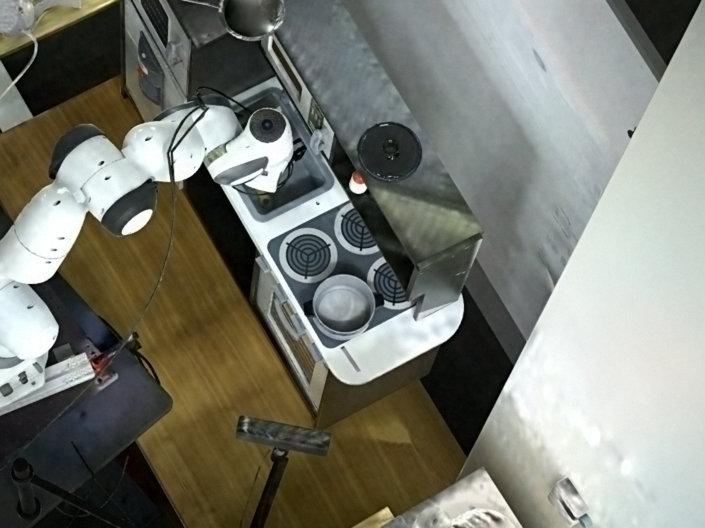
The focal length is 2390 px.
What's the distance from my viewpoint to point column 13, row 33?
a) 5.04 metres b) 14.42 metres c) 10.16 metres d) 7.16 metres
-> a)
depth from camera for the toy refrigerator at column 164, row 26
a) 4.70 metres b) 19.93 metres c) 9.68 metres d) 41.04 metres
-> a)
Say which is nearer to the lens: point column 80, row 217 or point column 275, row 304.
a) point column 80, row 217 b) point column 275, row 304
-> a)
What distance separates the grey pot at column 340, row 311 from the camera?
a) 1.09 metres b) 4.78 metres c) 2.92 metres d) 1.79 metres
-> b)
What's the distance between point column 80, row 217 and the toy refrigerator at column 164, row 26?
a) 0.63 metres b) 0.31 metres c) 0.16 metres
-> a)
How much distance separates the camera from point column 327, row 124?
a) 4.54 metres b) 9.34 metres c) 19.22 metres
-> a)
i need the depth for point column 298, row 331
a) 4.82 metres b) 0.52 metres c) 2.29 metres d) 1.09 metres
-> a)
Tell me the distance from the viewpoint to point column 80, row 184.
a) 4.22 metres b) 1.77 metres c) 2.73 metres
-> a)
